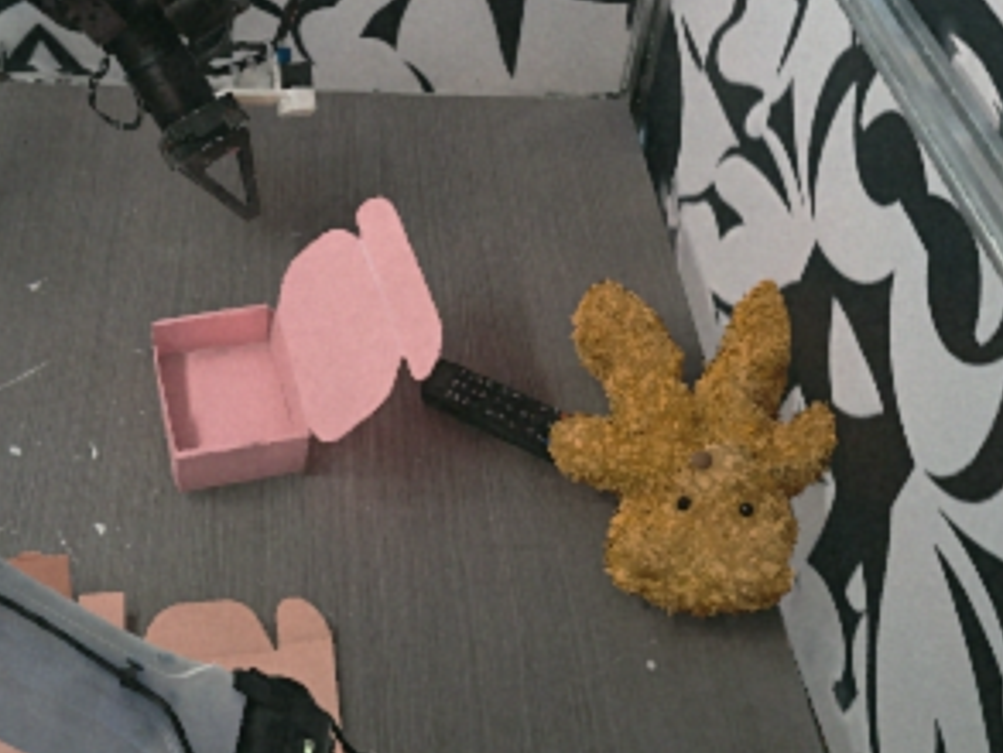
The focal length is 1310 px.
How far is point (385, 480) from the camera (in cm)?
105.2
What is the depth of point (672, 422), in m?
1.041
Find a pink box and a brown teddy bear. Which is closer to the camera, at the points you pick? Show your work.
Pink box: pixel (210, 419), depth ≈ 108.2 cm
Brown teddy bear: pixel (734, 542), depth ≈ 93.5 cm
Comparison: 93.5 < 108.2
Answer: brown teddy bear
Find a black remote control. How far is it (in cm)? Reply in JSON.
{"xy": [487, 415], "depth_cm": 108.5}
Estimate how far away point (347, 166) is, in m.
1.360
